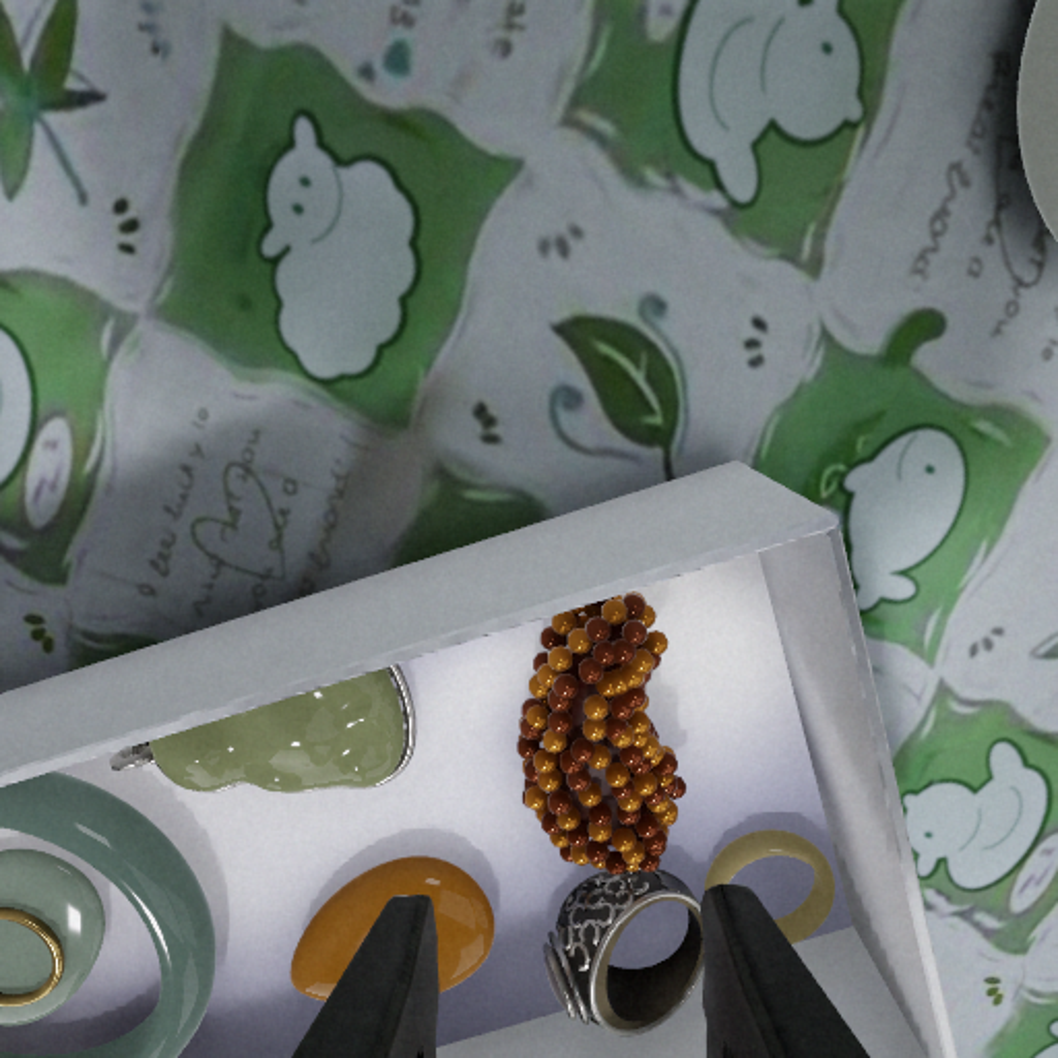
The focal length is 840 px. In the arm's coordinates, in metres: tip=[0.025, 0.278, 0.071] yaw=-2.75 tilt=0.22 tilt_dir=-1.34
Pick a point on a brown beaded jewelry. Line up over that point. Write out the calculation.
Brown beaded jewelry: at (577, 709)
Spot straight below the gripper: (551, 753)
Gap right in the picture ≈ 0.004 m
Gap up in the picture ≈ 0.007 m
Picture right, in the arm's axes = (cos(yaw), sin(yaw)) = (cos(-2.75), sin(-2.75)) = (-0.924, -0.382)
Picture up, in the arm's axes = (-sin(yaw), cos(yaw)) = (0.382, -0.924)
Move = gap right * picture right + gap up * picture up = 0.004 * (-0.924, -0.382) + 0.007 * (0.382, -0.924) = (-0.001, -0.008) m
New position = tip + move = (0.025, 0.278) + (-0.001, -0.008) = (0.024, 0.270) m
Length of the move = sqrt((-0.001)^2 + (-0.008)^2) = 0.008 m
Lined up before the move (within 0.02 m)? 0.008 < 0.02, so yes
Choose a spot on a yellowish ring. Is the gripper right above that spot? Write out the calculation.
Yellowish ring: at (734, 856)
Spot straight below the gripper: (551, 753)
Gap right in the picture ≈ 0.031 m
Gap up in the picture ≈ -0.024 m
Picture right, in the arm's axes = (cos(yaw), sin(yaw)) = (cos(-2.75), sin(-2.75)) = (-0.924, -0.382)
Picture up, in the arm's axes = (-sin(yaw), cos(yaw)) = (0.382, -0.924)
Move = gap right * picture right + gap up * picture up = 0.031 * (-0.924, -0.382) + (-0.024) * (0.382, -0.924) = (-0.038, 0.010) m
New position = tip + move = (0.025, 0.278) + (-0.038, 0.010) = (-0.013, 0.288) m
Length of the move = sqrt((-0.038)^2 + 0.010^2) = 0.039 m
Lined up (within 0.02 m)? 0.039 >= 0.02, so no
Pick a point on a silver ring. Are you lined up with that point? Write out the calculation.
Silver ring: at (674, 982)
Spot straight below the gripper: (551, 753)
Gap right in the picture ≈ 0.021 m
Gap up in the picture ≈ -0.049 m
Picture right, in the arm's axes = (cos(yaw), sin(yaw)) = (cos(-2.75), sin(-2.75)) = (-0.924, -0.382)
Picture up, in the arm's axes = (-sin(yaw), cos(yaw)) = (0.382, -0.924)
Move = gap right * picture right + gap up * picture up = 0.021 * (-0.924, -0.382) + (-0.049) * (0.382, -0.924) = (-0.038, 0.037) m
New position = tip + move = (0.025, 0.278) + (-0.038, 0.037) = (-0.013, 0.315) m
Length of the move = sqrt((-0.038)^2 + 0.037^2) = 0.053 m
Lined up (within 0.02 m)? 0.053 >= 0.02, so no
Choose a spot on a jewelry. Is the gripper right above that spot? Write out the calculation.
Jewelry: at (54, 980)
Spot straight below the gripper: (551, 753)
Gap right in the picture ≈ -0.088 m
Gap up in the picture ≈ -0.043 m
Picture right, in the arm's axes = (cos(yaw), sin(yaw)) = (cos(-2.75), sin(-2.75)) = (-0.924, -0.382)
Picture up, in the arm's axes = (-sin(yaw), cos(yaw)) = (0.382, -0.924)
Move = gap right * picture right + gap up * picture up = -0.088 * (-0.924, -0.382) + (-0.043) * (0.382, -0.924) = (0.065, 0.073) m
New position = tip + move = (0.025, 0.278) + (0.065, 0.073) = (0.090, 0.351) m
Length of the move = sqrt(0.065^2 + 0.073^2) = 0.098 m
Lined up (within 0.02 m)? 0.098 >= 0.02, so no
